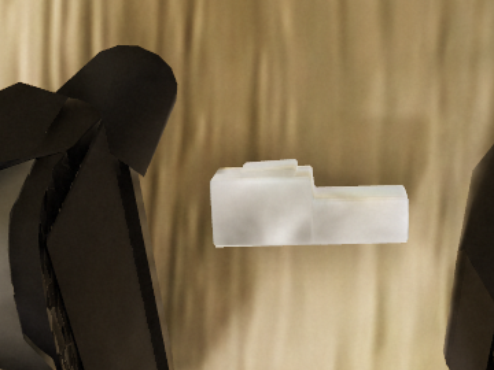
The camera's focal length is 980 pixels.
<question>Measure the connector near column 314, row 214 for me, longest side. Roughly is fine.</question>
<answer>1 inch</answer>
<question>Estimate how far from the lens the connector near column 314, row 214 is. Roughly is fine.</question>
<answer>5 inches</answer>
